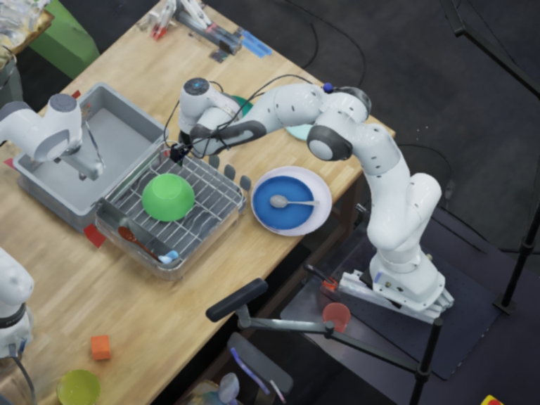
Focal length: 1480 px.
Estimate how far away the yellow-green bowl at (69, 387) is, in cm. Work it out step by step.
True size: about 12.0 cm
Edge pixels: (57, 387), (100, 387)
Size in pixels = 100 - 57 = 43 px
Distance from the camera = focal length * true size / size in pixels = 1480 * 12.0 / 43 = 413.0 cm
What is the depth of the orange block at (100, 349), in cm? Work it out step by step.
True size: about 7.0 cm
Edge pixels: (99, 335), (101, 359)
Size in pixels = sqrt((101 - 99)^2 + (359 - 335)^2) = 24 px
Distance from the camera = focal length * true size / size in pixels = 1480 * 7.0 / 24 = 431.7 cm
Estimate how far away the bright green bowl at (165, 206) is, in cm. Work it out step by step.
True size: about 14.6 cm
Edge pixels: (150, 215), (185, 180)
Size in pixels = sqrt((185 - 150)^2 + (215 - 180)^2) = 49 px
Distance from the camera = focal length * true size / size in pixels = 1480 * 14.6 / 49 = 441.0 cm
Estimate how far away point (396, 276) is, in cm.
416.9
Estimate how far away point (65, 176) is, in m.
4.489
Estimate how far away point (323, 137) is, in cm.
376.8
